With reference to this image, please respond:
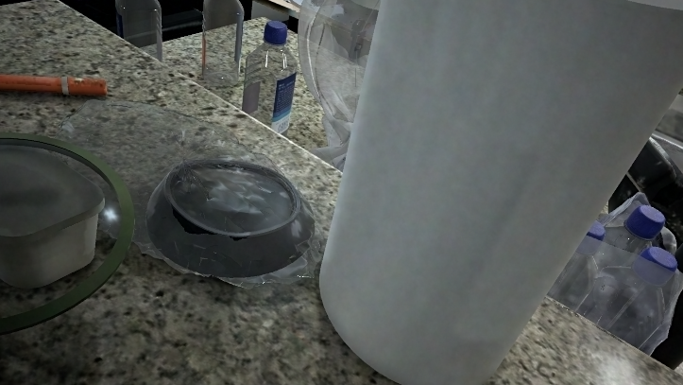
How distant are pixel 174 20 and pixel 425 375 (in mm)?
1839

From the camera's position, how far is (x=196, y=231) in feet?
1.381

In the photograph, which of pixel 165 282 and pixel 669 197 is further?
pixel 669 197

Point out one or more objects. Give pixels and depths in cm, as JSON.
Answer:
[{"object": "empty water bottle", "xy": [219, 21], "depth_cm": 82.2}, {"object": "orange marker", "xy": [57, 83], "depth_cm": 57.3}]

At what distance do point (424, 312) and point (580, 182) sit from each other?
0.128 metres

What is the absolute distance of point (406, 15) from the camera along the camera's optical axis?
0.261 m

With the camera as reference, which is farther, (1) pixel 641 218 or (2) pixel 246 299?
(1) pixel 641 218

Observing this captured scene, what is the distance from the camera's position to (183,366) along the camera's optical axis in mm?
361

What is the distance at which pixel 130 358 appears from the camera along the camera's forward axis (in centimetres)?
35.9

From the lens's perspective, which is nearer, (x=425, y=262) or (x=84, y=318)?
(x=425, y=262)

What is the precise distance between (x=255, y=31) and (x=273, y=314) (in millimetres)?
828

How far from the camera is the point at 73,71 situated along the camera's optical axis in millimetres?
629

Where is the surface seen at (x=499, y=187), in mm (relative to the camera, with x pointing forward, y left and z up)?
(261, -80, 2)

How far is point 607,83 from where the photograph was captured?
0.221 metres

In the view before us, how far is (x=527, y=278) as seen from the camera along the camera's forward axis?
0.987 feet

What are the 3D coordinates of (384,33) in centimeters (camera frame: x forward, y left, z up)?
(28.7, -2.4, 8.8)

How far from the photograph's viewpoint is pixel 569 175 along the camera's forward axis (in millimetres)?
252

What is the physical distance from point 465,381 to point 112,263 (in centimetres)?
25.4
